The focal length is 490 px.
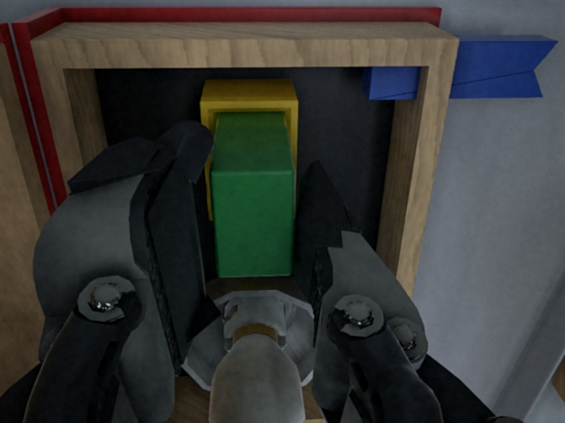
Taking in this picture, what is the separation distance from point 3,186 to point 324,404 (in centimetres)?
9.9

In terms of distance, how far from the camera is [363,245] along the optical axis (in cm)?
10.9

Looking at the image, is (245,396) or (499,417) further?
(245,396)

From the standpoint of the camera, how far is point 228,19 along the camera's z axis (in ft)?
0.475

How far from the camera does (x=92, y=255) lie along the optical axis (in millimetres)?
85

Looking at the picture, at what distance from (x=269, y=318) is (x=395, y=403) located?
0.363 ft

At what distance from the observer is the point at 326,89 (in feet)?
0.516

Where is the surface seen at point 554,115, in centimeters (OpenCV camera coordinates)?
(9.6, -3.4, 17.2)

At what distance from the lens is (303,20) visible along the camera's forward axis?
146 millimetres

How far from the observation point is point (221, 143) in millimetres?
118

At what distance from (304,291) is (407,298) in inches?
1.19

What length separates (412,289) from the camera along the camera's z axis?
16.8cm

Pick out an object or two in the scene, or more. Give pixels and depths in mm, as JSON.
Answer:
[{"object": "green block", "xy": [237, 190], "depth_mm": 108}]

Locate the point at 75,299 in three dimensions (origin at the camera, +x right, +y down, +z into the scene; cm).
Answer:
(-3.8, 1.6, 9.0)

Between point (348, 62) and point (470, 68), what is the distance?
37 mm

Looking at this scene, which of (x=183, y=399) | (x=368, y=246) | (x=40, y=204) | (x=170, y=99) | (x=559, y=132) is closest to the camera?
(x=368, y=246)

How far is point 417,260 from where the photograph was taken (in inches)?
6.38

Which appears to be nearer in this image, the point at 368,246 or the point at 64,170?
the point at 368,246
